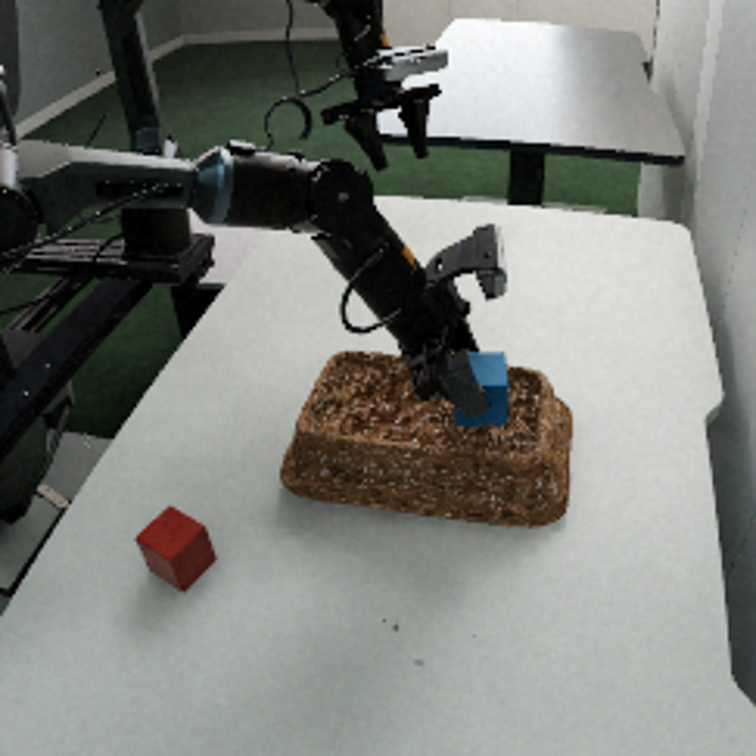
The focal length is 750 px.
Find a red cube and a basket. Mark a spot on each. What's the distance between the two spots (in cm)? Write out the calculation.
Red cube: at (191, 552), depth ≈ 62.8 cm
Basket: at (374, 381), depth ≈ 78.8 cm
Difference across the image ≈ 21.5 cm
Depth difference = 78.8 − 62.8 = 16.0 cm
Total distance = √(difference across the image² + depth difference²) = √(21.5² + 16.0²) = 26.8 cm
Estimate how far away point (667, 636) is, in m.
0.616
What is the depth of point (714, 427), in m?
1.047
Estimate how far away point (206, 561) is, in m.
0.653
